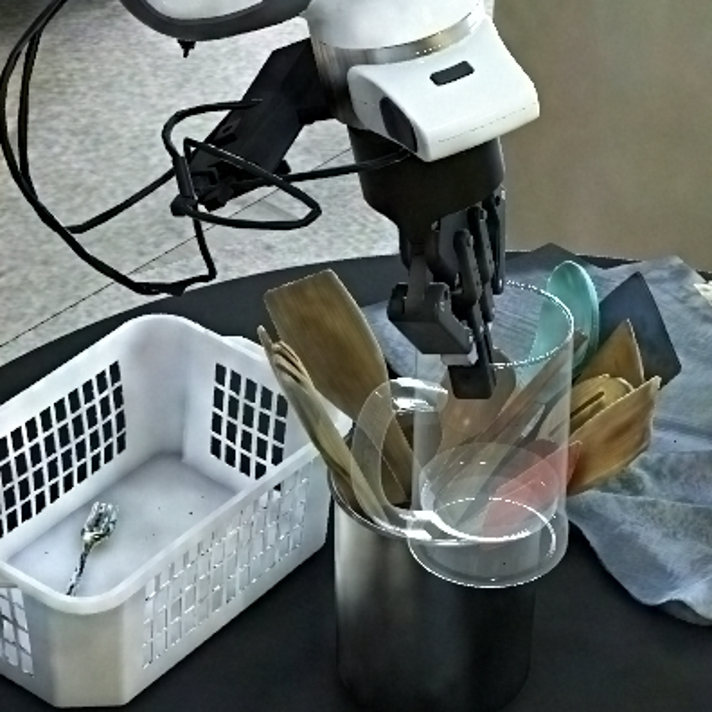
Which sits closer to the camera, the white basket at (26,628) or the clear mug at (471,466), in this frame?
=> The clear mug.
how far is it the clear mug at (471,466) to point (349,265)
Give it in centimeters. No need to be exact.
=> About 72 centimetres.
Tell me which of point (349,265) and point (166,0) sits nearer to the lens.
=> Point (166,0).
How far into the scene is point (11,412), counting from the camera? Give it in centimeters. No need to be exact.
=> About 198 centimetres.
